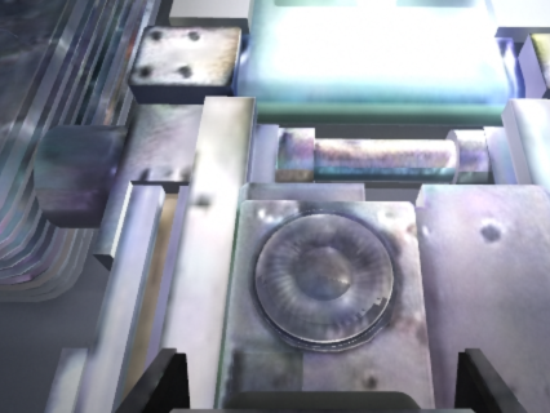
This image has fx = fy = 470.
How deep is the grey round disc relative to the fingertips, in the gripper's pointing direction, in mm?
22 millimeters.
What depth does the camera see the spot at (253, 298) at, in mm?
149 millimeters.
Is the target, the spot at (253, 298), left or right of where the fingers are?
Left.
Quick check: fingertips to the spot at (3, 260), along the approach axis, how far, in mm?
101 millimeters.
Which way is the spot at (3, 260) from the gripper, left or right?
Left.
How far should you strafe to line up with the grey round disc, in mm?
5 millimeters to the left.
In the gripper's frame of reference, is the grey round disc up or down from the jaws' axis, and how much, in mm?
21 millimeters up.
